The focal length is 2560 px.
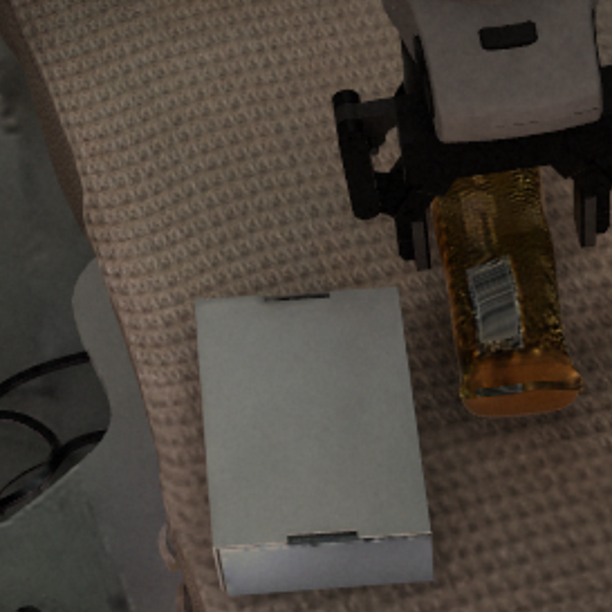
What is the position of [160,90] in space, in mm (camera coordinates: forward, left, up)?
(1277, 73, 107)

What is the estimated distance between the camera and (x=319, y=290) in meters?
1.195

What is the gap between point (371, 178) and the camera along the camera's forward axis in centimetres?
110.5

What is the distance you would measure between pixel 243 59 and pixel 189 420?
0.721 ft

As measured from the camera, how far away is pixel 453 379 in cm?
116.0

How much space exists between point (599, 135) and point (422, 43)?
0.259ft

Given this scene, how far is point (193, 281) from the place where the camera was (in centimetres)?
120.3

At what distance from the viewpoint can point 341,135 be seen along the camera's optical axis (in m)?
1.081

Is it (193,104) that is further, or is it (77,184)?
(77,184)

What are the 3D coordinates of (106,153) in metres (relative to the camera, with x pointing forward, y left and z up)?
(1.256, 0.098, 0.075)

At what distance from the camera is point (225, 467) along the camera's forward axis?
3.579 ft

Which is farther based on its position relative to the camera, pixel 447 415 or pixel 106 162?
pixel 106 162

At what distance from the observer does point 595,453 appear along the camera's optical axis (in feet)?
3.704

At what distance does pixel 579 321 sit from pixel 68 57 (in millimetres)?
305

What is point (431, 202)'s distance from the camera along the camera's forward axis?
46.14 inches

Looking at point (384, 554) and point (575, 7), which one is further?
point (384, 554)

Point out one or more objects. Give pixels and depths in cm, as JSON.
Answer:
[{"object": "white box", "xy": [290, 413], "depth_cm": 110.5}, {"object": "gold snack package", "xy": [514, 332], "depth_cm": 111.4}]

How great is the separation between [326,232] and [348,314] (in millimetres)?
91
